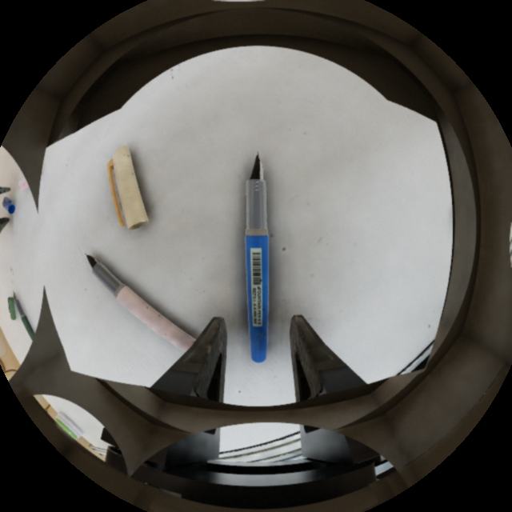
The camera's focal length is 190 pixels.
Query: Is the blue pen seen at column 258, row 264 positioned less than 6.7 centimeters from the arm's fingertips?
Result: yep
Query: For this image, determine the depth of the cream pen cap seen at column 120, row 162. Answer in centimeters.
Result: roughly 8.6 centimeters
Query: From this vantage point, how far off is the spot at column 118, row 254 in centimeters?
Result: roughly 10.8 centimeters
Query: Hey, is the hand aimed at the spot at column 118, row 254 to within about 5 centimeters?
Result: nope
